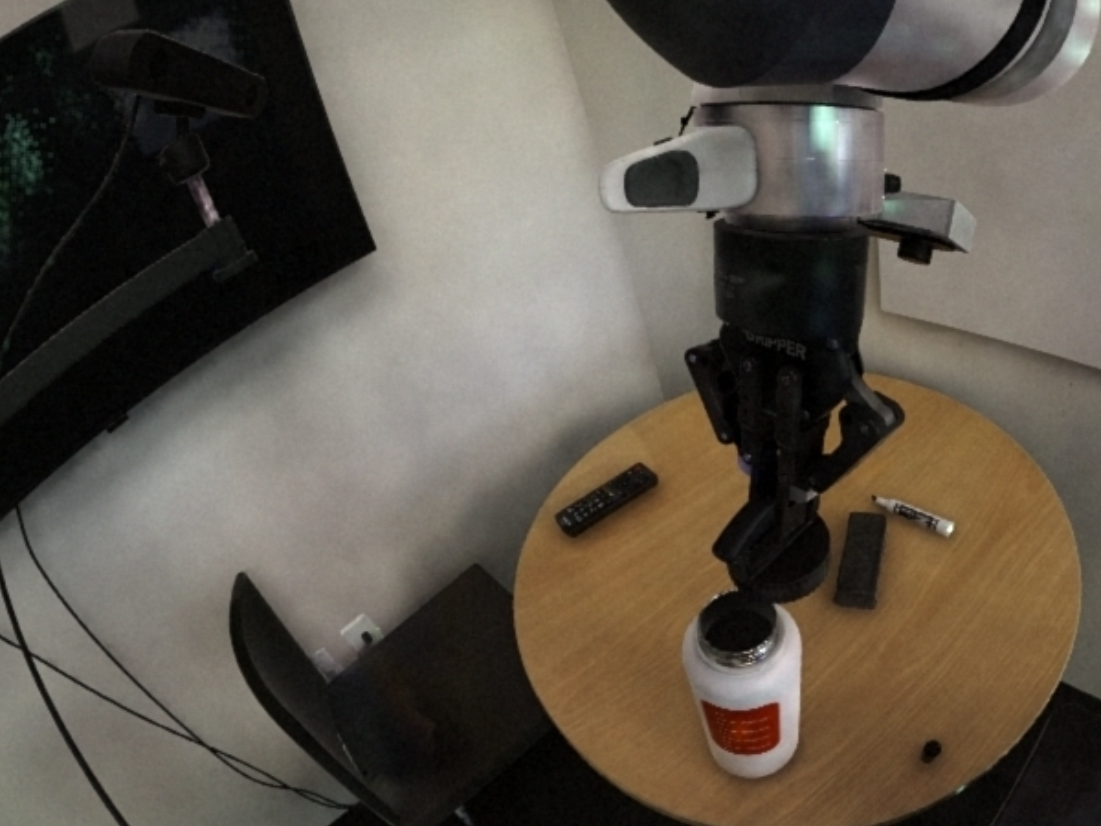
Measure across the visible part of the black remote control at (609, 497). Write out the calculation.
Actual size ≈ 15.8 cm
Edge pixels: (561, 528), (652, 471)
Size in the image = √((652 - 561)² + (528 - 471)²) = 107 px
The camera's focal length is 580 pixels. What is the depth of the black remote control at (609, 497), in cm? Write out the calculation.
Distance = focal length · actual size / size in the image = 580 · 15.8 / 107 = 85.6 cm
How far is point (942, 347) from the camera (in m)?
0.817
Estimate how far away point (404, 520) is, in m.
1.099
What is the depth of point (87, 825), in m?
0.694
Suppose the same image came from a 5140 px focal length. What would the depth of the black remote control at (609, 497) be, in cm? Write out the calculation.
Distance = focal length · actual size / size in the image = 5140 · 15.8 / 107 = 759.0 cm
